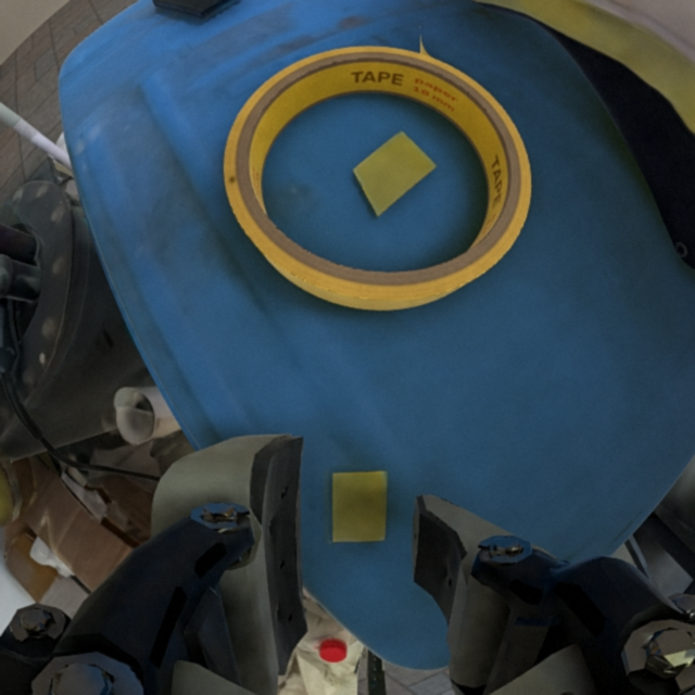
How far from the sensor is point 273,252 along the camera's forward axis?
0.081m

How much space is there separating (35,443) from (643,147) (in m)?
0.616

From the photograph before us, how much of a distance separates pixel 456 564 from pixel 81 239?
13.32 inches

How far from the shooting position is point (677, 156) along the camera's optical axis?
2.83 inches

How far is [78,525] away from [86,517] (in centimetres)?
1.8

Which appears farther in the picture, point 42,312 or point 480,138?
point 42,312

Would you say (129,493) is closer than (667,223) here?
No

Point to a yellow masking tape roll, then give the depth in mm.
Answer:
(443, 88), 88 mm

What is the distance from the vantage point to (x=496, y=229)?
8.2 cm

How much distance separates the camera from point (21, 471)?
0.349 metres

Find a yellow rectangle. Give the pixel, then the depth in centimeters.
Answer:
(361, 520), 9.7 centimeters

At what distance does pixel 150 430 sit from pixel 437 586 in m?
0.536

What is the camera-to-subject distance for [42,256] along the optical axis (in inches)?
9.59

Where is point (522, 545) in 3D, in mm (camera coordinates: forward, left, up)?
(42, -27, -31)

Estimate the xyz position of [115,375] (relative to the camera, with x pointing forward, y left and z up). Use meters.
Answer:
(0.368, 0.294, -0.035)

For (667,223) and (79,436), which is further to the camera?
(79,436)

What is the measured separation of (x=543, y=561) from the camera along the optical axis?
35 millimetres

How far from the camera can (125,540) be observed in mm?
412

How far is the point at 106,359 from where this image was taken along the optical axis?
0.325 meters
